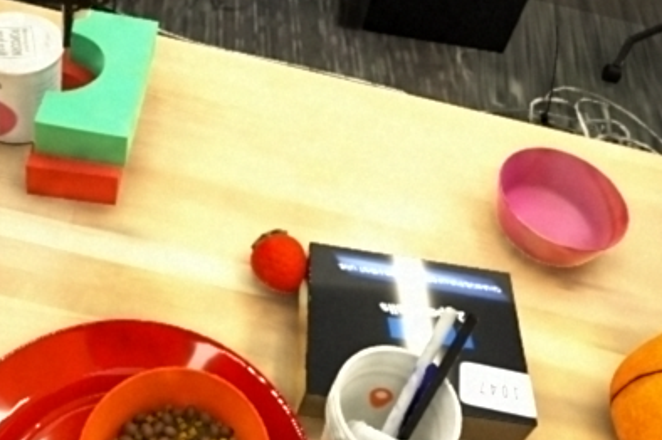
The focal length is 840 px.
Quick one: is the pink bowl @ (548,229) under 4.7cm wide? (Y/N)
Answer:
N
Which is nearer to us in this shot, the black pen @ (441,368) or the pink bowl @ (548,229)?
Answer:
the black pen
